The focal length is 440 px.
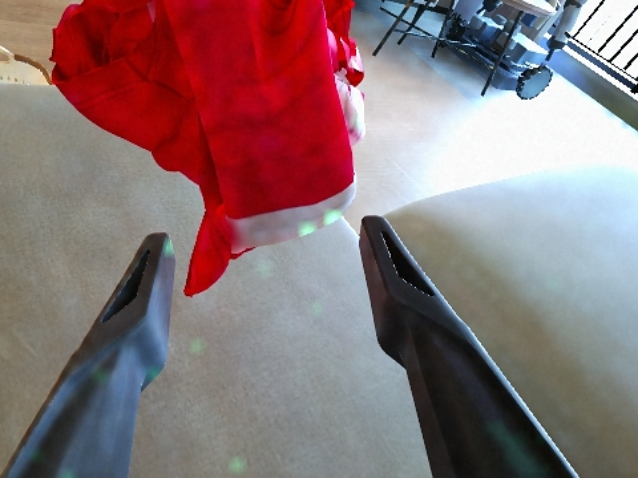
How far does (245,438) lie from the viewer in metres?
0.303

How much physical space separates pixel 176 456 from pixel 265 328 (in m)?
0.123

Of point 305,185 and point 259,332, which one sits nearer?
point 305,185

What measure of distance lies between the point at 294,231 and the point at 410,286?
0.198ft

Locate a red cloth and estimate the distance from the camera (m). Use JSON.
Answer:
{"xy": [275, 96], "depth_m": 0.100}

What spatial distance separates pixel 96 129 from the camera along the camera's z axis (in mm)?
470

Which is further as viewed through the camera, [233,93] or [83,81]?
[83,81]

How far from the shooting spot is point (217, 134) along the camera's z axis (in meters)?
0.106

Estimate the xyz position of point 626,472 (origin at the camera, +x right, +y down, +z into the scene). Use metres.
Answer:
(0.330, 0.252, 0.509)

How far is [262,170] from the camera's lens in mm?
113

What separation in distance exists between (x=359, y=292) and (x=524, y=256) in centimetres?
34.5

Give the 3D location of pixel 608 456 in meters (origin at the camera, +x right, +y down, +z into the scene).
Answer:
(0.314, 0.238, 0.513)

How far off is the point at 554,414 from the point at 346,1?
526 millimetres

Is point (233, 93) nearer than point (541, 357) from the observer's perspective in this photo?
Yes

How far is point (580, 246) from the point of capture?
78.4 cm

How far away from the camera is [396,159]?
1518mm

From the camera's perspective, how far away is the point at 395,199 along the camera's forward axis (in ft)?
4.402

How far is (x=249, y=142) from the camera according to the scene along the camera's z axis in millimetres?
107
